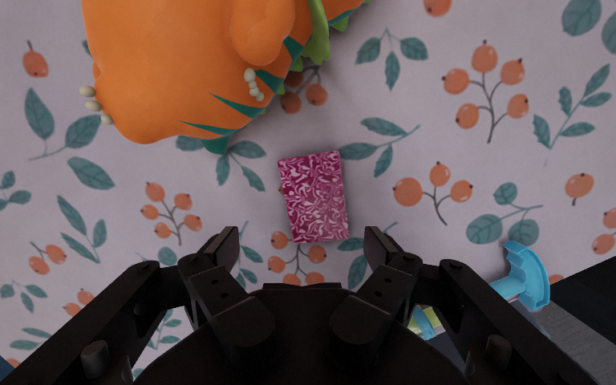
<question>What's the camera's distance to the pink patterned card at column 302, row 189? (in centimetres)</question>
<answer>Roughly 20.5 centimetres</answer>
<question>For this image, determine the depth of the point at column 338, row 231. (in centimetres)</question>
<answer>Roughly 21.1 centimetres</answer>
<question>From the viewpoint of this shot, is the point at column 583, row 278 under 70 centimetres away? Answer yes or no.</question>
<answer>Yes</answer>
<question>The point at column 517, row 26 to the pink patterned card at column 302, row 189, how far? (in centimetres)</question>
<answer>Roughly 22.2 centimetres</answer>
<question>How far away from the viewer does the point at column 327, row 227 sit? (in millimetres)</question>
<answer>Roughly 212 millimetres</answer>
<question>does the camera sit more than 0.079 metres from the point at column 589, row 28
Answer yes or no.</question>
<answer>Yes</answer>
